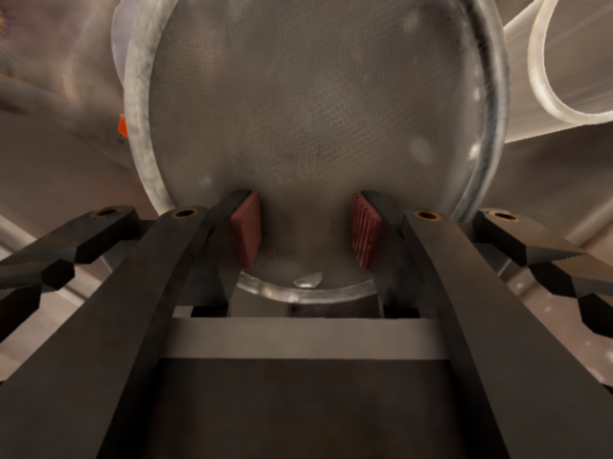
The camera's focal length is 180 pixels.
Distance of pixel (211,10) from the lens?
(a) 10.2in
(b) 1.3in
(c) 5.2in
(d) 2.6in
d
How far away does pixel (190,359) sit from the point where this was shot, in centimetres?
2.1cm
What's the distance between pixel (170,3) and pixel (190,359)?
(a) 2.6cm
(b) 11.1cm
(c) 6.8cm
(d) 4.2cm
b
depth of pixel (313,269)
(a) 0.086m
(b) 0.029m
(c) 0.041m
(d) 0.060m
a
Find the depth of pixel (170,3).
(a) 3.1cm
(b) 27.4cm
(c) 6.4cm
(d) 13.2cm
c
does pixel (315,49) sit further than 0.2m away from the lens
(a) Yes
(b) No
b
